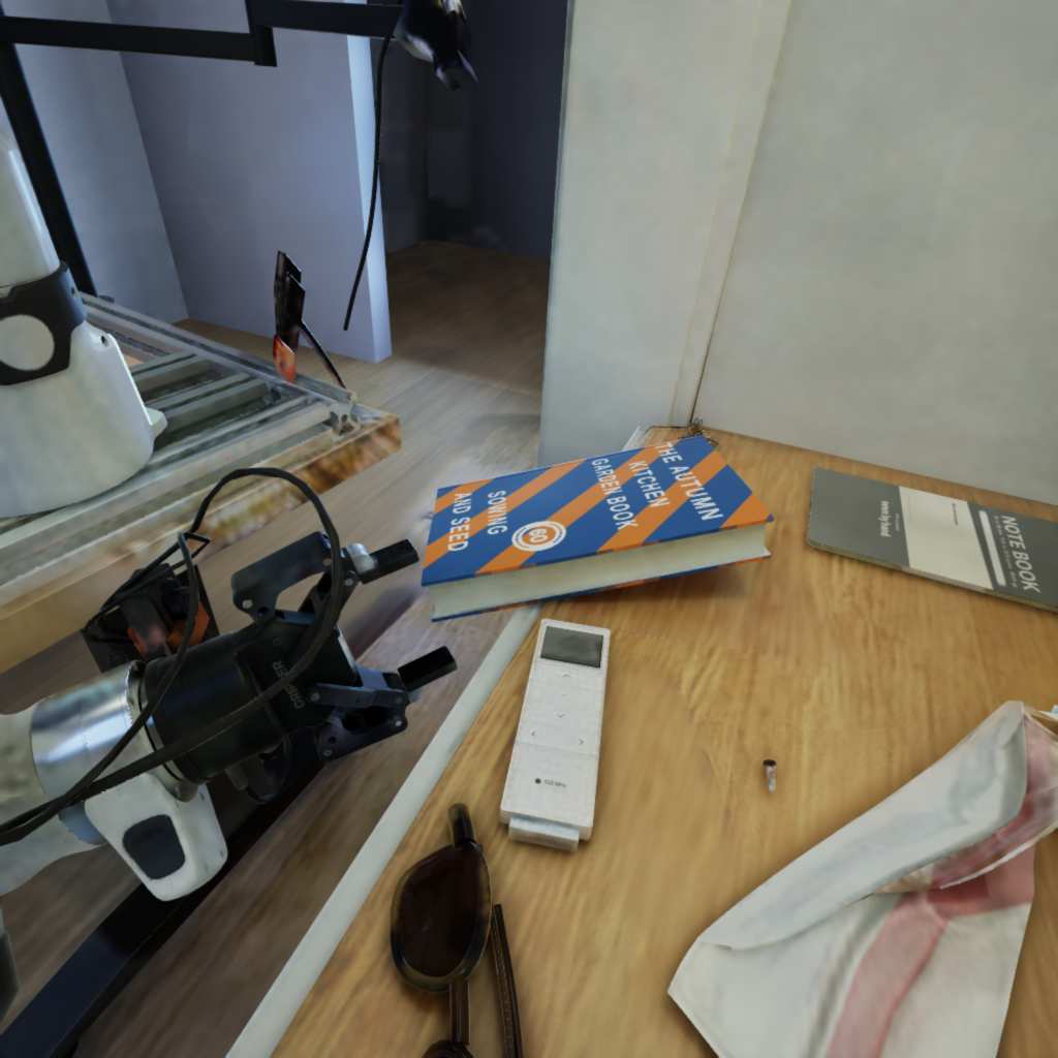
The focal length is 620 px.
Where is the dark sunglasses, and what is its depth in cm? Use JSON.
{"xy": [442, 902], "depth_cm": 25.2}
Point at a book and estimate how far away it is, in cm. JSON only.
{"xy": [478, 565], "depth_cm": 41.1}
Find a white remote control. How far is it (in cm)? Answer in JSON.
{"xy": [559, 684], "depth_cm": 34.5}
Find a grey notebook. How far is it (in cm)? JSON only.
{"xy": [912, 521], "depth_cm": 51.6}
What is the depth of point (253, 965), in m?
0.861
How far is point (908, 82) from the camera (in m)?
0.453
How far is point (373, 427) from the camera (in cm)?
63.6
